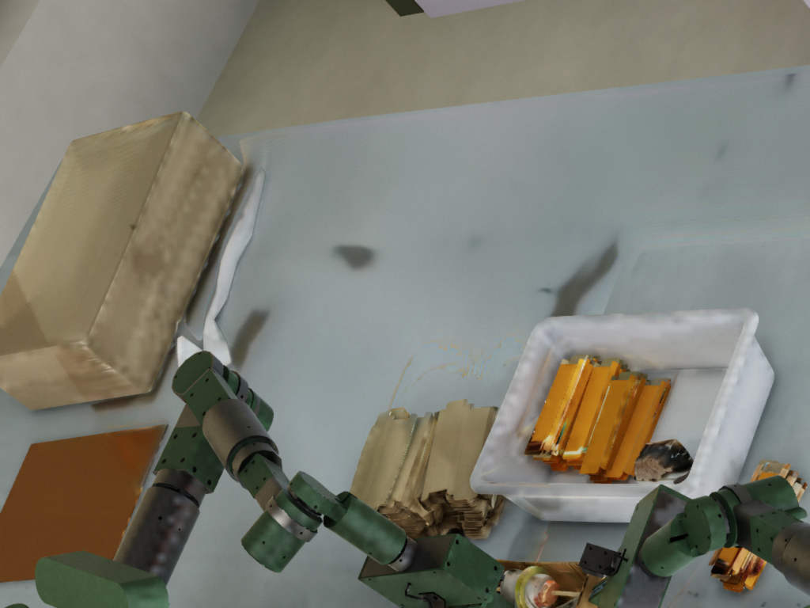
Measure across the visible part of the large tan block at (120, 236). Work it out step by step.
Real span ≈ 47.8 cm
Opposite edges: (49, 407), (172, 113)
Span in pixels = √((172 − 49)² + (407 − 113)²) = 319 px
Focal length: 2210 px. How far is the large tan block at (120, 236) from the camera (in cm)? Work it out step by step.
Depth = focal length × real span ÷ span in pixels = 2210 × 47.8 ÷ 319 = 331.2 cm
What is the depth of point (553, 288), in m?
2.77
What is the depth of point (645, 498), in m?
2.24
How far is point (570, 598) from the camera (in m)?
2.41
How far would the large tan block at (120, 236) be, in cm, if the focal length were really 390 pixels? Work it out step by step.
Depth = focal length × real span ÷ span in pixels = 390 × 47.8 ÷ 319 = 58.4 cm
